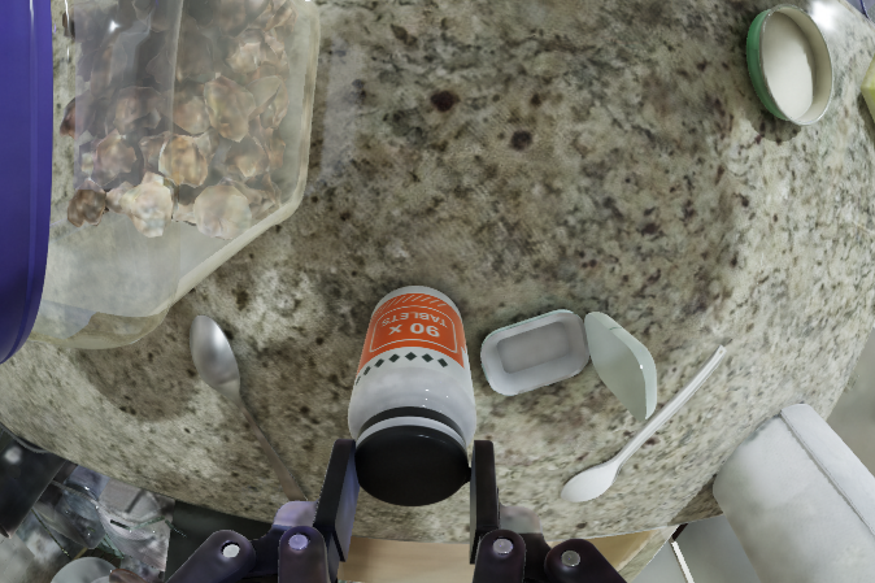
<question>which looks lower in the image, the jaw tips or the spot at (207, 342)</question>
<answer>The jaw tips are lower in the image.</answer>
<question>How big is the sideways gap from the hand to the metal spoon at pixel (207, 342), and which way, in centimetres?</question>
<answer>To be in line with the metal spoon at pixel (207, 342), the fingertips should slide 13 cm to the left.</answer>
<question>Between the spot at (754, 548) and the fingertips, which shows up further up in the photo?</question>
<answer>In the photo, the fingertips appear further up.</answer>
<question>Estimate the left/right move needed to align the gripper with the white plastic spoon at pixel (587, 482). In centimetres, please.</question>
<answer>Seen from the wrist camera, the white plastic spoon at pixel (587, 482) is offset from the fingertips by 13 cm to the right.</answer>
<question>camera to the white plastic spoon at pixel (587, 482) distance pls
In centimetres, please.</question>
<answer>From where the picture was taken, the white plastic spoon at pixel (587, 482) is about 27 cm away.</answer>
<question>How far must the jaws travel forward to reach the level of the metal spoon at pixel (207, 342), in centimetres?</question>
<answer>For the fingertips to be even with the metal spoon at pixel (207, 342), the arm must advance 9 cm.</answer>
